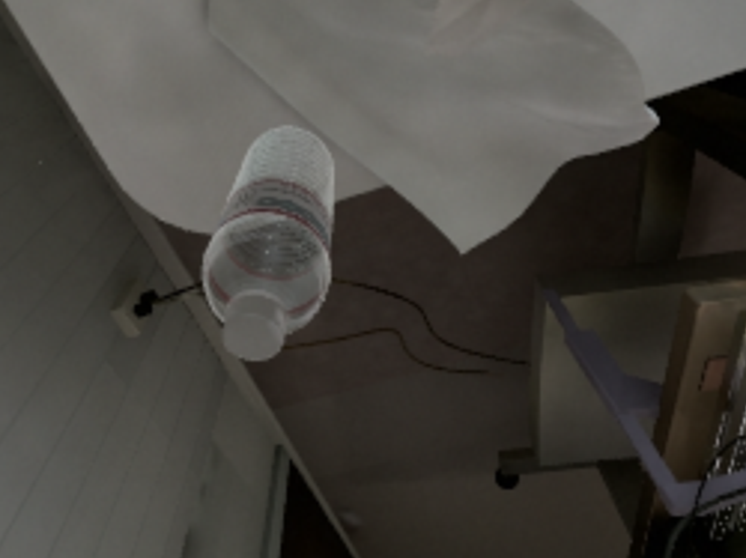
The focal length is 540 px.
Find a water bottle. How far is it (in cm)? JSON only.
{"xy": [267, 207], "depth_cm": 26.4}
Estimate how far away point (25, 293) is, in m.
0.888
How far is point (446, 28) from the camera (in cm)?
19.7
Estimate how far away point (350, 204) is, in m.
1.233
